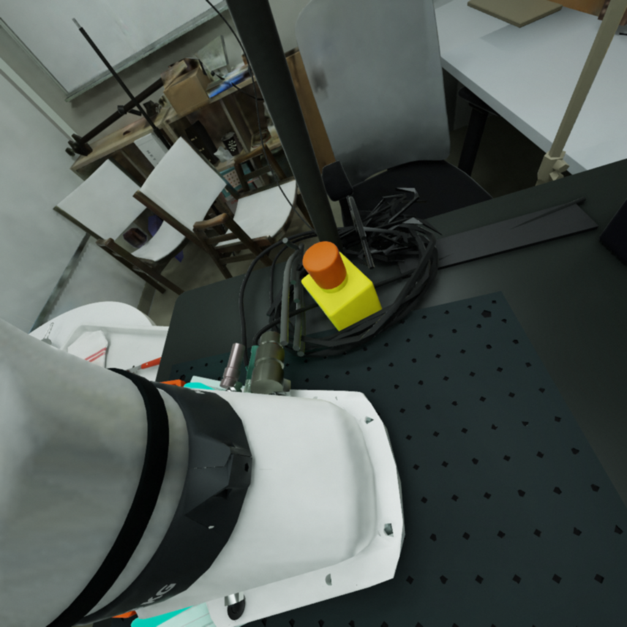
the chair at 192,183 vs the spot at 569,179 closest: the spot at 569,179
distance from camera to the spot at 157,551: 12.7 cm
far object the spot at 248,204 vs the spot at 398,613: the spot at 248,204
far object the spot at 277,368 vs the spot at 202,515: the spot at 277,368
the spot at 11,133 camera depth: 142.0 cm
